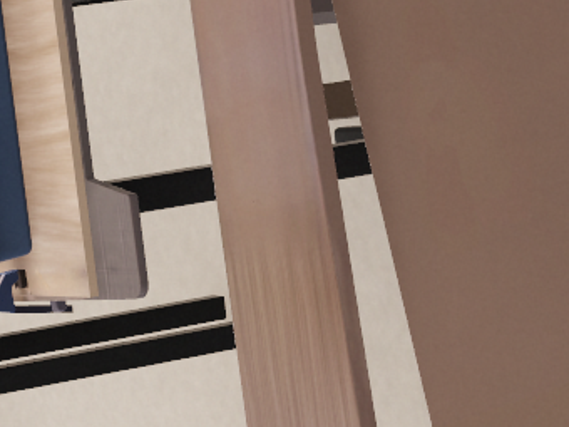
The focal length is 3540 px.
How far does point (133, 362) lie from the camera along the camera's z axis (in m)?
4.99

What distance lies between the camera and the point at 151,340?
197.10 inches

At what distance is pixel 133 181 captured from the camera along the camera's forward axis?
176.38 inches

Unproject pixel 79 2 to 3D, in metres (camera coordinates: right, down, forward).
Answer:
(-0.257, -0.265, 4.438)

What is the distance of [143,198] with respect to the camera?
14.723ft

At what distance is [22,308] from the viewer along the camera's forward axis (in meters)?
4.45

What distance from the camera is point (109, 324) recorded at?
5.30 metres

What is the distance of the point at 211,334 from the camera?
505.9cm

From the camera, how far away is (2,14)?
14.403 ft

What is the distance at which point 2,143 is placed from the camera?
172.63 inches
